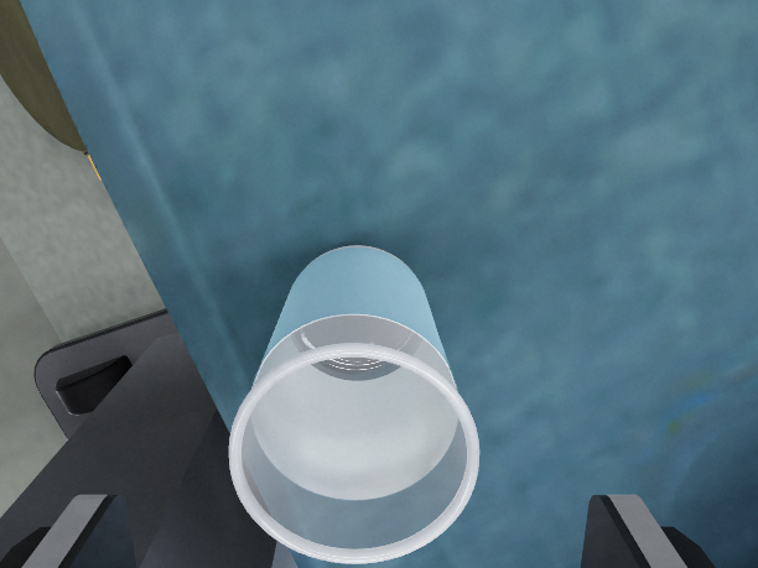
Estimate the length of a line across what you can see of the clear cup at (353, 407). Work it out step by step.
Physical span: about 5.1 cm
Opposite edges: (229, 455), (452, 370)
Apparent span = sqrt((452 - 229)^2 + (455 - 370)^2) = 239 px
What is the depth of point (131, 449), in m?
0.489
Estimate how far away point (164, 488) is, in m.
0.417
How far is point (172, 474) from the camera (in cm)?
43.1
